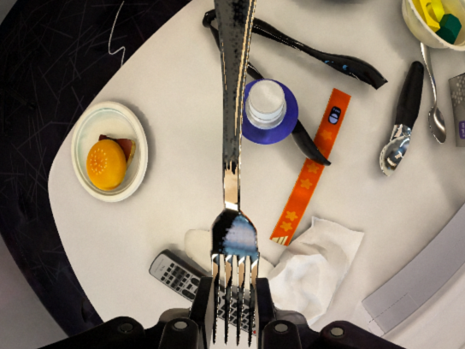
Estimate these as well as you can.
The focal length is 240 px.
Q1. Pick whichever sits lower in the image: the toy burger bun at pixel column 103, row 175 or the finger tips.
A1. The finger tips are lower in the image.

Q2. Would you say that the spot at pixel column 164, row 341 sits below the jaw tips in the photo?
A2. Yes.

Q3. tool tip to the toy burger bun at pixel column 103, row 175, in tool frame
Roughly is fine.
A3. Travel 19 centimetres left, 4 centimetres up and 19 centimetres forward.

